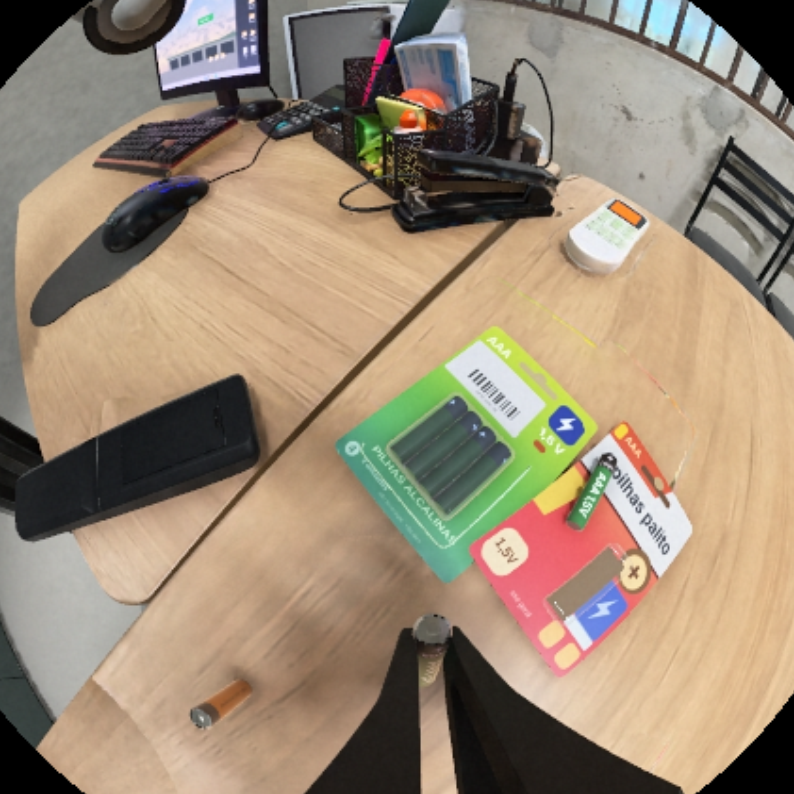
[request] how to center the jaws on the teal ruler? left or right, up or down, how much
[reply] Needs 0.7 inches right and 15.1 inches up to point at the teal ruler.
[request] How far is the black stapler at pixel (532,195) from the fingertips, broken down into sideways, up-down and forward-back?
[reply] Looks like 4.5 inches right, 8.3 inches up and 8.2 inches forward.
[request] How close are the fingertips to the black remote at pixel (93,485), distance-wise?
[reply] The fingertips are 7.4 inches from the black remote at pixel (93,485).
[request] Am I closer to the black rectangular slab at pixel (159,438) or to the green battery pack at pixel (449,470)?
[reply] Go with the green battery pack.
